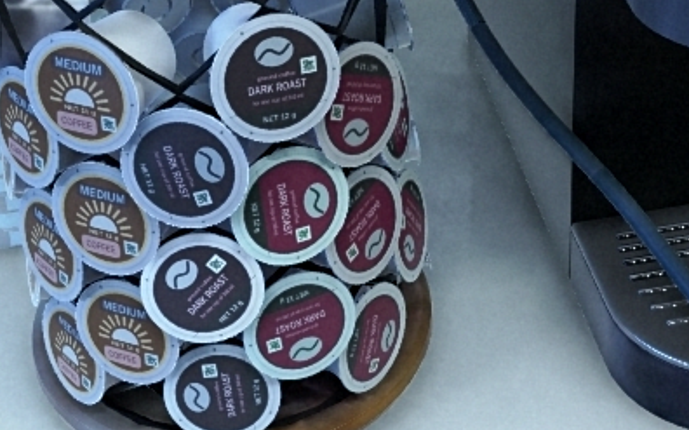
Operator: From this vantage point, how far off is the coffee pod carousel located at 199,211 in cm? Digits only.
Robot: 69.9
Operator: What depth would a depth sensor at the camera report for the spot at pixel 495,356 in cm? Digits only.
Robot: 85.8
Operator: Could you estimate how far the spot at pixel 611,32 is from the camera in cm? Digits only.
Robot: 80.3
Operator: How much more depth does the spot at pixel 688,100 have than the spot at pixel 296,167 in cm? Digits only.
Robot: 11.9
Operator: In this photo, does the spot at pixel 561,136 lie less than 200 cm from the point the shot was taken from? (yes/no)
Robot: Yes
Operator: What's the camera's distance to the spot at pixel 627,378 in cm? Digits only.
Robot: 82.5
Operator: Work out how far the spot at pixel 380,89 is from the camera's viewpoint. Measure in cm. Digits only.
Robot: 72.6
